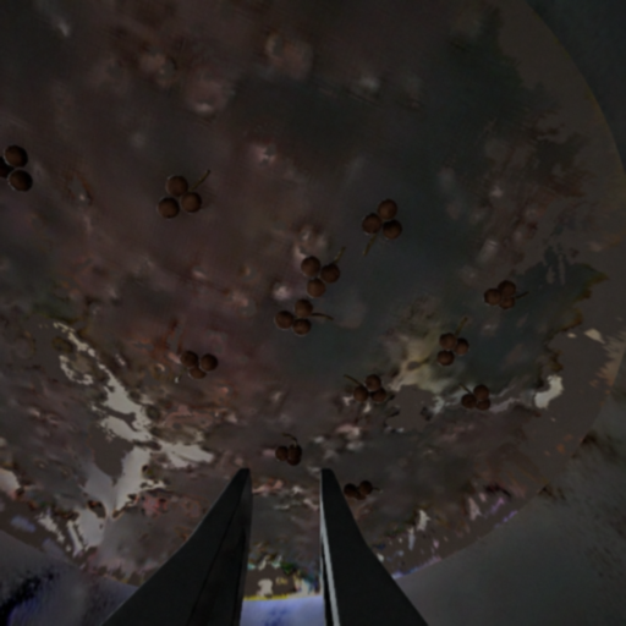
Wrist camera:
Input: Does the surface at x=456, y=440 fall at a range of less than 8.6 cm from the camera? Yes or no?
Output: no
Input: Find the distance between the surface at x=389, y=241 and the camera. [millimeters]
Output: 101 mm
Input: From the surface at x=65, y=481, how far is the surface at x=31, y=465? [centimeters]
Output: 1.2 cm
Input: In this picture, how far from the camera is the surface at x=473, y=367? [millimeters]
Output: 125 mm
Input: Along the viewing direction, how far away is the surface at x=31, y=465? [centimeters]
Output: 15.0 cm
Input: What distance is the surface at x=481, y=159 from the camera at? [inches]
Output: 3.9 in
